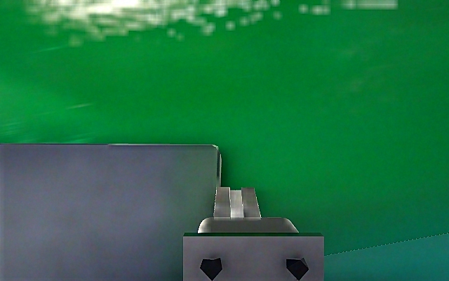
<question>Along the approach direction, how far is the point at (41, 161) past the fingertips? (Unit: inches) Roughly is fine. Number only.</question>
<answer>1</answer>
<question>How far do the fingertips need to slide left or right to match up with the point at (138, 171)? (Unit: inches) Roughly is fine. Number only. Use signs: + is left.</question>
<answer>2</answer>
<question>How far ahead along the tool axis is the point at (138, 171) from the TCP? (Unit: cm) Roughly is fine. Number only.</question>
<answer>2</answer>
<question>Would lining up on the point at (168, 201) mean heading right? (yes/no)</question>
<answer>no</answer>
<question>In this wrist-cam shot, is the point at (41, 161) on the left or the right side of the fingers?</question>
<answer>left</answer>
